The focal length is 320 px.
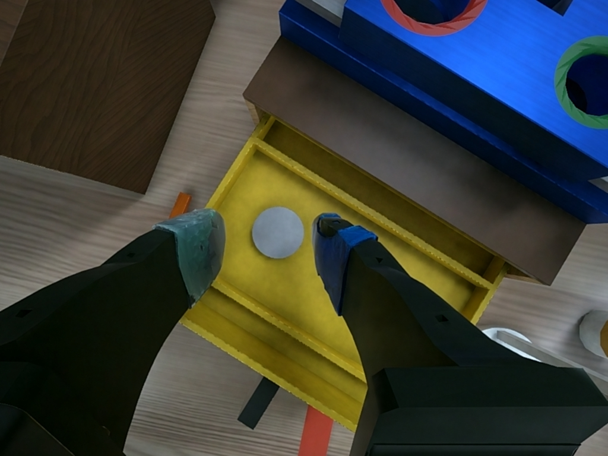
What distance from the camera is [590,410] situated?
0.126 feet

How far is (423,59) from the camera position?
9.2cm

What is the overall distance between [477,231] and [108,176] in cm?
19.5

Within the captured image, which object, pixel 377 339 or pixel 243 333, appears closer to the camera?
pixel 377 339

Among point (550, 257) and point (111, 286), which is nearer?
point (111, 286)

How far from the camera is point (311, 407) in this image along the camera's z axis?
0.756 feet

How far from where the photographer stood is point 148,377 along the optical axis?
0.23 meters

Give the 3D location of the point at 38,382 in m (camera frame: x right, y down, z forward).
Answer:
(-0.033, 0.020, 0.040)

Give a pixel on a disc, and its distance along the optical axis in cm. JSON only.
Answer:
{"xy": [274, 228], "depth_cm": 14.6}

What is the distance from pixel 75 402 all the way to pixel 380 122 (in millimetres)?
119

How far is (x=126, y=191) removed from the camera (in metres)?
0.23

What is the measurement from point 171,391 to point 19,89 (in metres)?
0.20

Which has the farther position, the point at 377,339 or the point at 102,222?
the point at 102,222

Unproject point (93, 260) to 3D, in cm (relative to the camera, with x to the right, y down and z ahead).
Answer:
(-15.4, 2.4, 23.3)

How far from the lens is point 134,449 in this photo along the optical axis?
0.23 metres

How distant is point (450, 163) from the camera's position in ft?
0.40

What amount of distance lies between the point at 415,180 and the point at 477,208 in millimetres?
26

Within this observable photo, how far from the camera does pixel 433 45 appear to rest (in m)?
0.09
